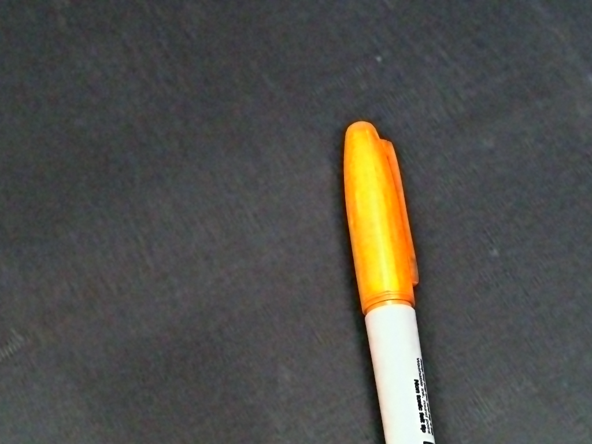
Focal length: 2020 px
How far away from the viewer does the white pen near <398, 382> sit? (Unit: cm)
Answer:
roughly 48.2 centimetres
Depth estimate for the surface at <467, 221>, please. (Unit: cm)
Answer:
roughly 51.3 centimetres
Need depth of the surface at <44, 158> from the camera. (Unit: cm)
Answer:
roughly 52.8 centimetres
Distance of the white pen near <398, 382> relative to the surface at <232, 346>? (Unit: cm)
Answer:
roughly 4.5 centimetres
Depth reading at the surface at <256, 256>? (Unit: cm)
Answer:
roughly 51.2 centimetres
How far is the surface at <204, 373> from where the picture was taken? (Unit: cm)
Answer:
roughly 49.8 centimetres
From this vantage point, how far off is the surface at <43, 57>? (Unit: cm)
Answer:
roughly 54.1 centimetres
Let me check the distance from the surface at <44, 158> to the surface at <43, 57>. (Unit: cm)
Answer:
roughly 3.1 centimetres
